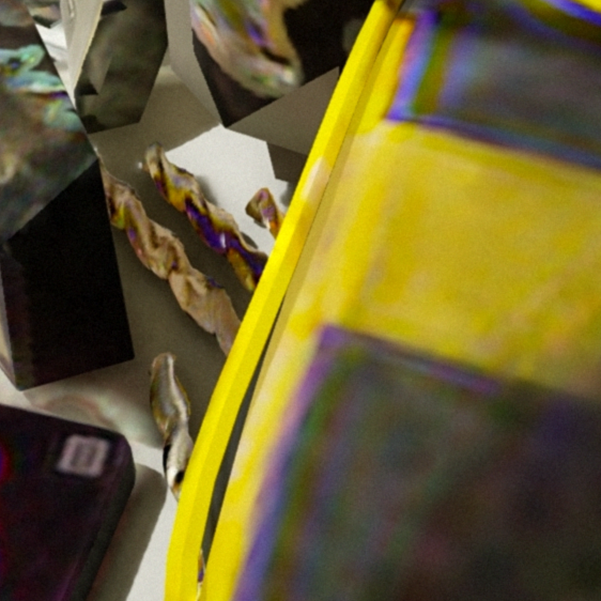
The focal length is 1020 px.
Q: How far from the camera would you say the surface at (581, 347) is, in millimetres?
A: I'd estimate 100 mm.
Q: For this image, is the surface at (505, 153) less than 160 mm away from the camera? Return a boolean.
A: True
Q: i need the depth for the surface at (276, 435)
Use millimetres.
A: 100 mm or so.
